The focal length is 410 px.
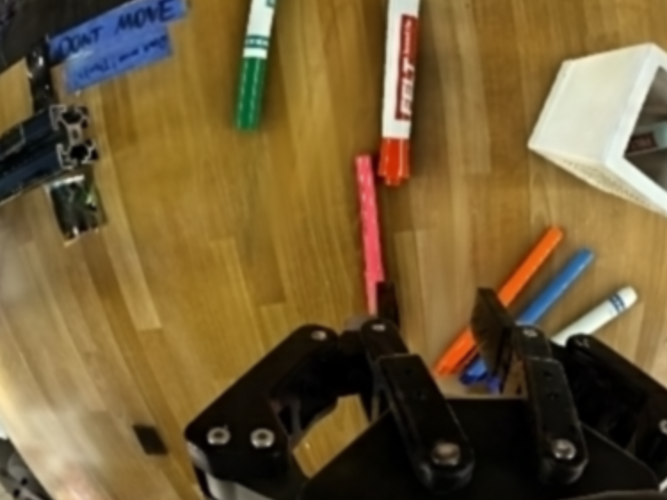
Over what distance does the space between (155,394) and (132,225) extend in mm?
153

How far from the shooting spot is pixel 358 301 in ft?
0.918

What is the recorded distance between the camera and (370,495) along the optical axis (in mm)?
66

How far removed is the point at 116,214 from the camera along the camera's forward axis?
275 millimetres

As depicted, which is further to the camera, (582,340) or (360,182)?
(360,182)

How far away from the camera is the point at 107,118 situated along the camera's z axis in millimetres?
253

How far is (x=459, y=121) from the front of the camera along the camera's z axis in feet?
0.778

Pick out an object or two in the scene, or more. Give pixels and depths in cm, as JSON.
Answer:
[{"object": "blue marker", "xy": [559, 285], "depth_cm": 25.3}, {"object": "red white marker", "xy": [397, 88], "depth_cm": 21.8}, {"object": "orange marker", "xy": [541, 248], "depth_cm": 24.7}, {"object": "pink pen", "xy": [365, 200], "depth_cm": 24.7}]

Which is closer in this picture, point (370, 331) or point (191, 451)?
point (191, 451)

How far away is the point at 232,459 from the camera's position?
7.4 centimetres

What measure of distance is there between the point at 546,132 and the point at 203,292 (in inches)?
10.03

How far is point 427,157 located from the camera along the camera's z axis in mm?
246

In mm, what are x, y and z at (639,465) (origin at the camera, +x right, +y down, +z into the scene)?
(69, 48, 64)

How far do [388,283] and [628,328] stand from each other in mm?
249

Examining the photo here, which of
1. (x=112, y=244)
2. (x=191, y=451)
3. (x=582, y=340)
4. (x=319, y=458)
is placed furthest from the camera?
(x=319, y=458)

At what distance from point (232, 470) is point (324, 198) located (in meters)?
0.202

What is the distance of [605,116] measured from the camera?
0.151 m

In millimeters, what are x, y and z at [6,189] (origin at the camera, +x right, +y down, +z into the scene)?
(-238, -51, 228)
